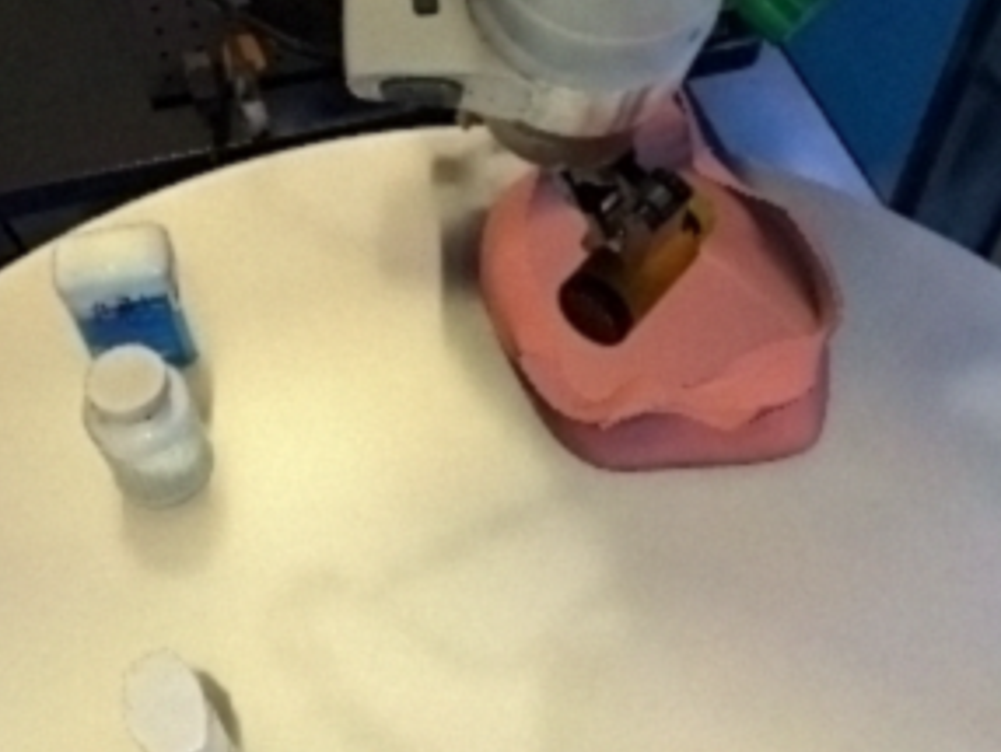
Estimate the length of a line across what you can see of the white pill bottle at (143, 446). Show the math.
Physical size: about 5.1 cm
Edge pixels: (105, 461), (202, 423)
Size in pixels = sqrt((202 - 105)^2 + (461 - 423)^2) = 104 px
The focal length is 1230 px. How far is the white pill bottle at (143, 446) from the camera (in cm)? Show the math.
Depth = focal length * physical size / size in pixels = 1230 * 5.1 / 104 = 60.3 cm
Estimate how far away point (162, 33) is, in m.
0.877
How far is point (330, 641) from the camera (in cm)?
62.5
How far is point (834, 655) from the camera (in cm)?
62.8
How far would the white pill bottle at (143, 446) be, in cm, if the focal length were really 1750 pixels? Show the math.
Depth = focal length * physical size / size in pixels = 1750 * 5.1 / 104 = 85.8 cm
